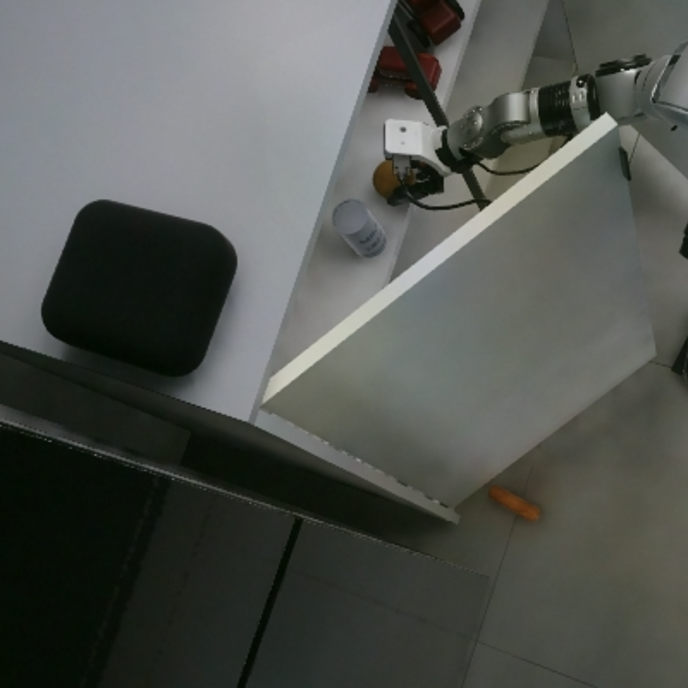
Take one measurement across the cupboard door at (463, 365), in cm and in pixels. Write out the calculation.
True size ≈ 46.8 cm
Endpoints: (351, 455), (636, 229)
Apparent size = √((636 − 351)² + (455 − 229)²) = 364 px
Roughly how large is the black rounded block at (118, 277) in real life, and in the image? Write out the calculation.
True size ≈ 18.6 cm
Endpoints: (59, 258), (221, 312)
Apparent size = √((221 − 59)² + (312 − 258)²) = 171 px
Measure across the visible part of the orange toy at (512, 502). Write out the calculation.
True size ≈ 10.1 cm
Endpoints: (490, 490), (538, 517)
Apparent size = √((538 − 490)² + (517 − 490)²) = 55 px
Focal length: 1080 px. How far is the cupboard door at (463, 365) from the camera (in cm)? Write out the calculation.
Depth = focal length × true size ÷ apparent size = 1080 × 46.8 ÷ 364 = 138.9 cm
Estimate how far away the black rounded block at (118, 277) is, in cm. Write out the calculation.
Depth = focal length × true size ÷ apparent size = 1080 × 18.6 ÷ 171 = 117.5 cm
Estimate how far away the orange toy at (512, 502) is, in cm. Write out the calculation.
Depth = focal length × true size ÷ apparent size = 1080 × 10.1 ÷ 55 = 198.3 cm
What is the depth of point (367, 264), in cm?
148.2
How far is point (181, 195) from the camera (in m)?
1.22
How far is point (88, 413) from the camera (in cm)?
195.0
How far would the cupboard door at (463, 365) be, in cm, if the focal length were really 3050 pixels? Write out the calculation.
Depth = focal length × true size ÷ apparent size = 3050 × 46.8 ÷ 364 = 392.1 cm
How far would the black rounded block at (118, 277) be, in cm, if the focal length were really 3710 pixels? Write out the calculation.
Depth = focal length × true size ÷ apparent size = 3710 × 18.6 ÷ 171 = 403.5 cm
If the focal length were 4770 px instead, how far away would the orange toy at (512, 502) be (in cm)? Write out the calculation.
Depth = focal length × true size ÷ apparent size = 4770 × 10.1 ÷ 55 = 875.9 cm
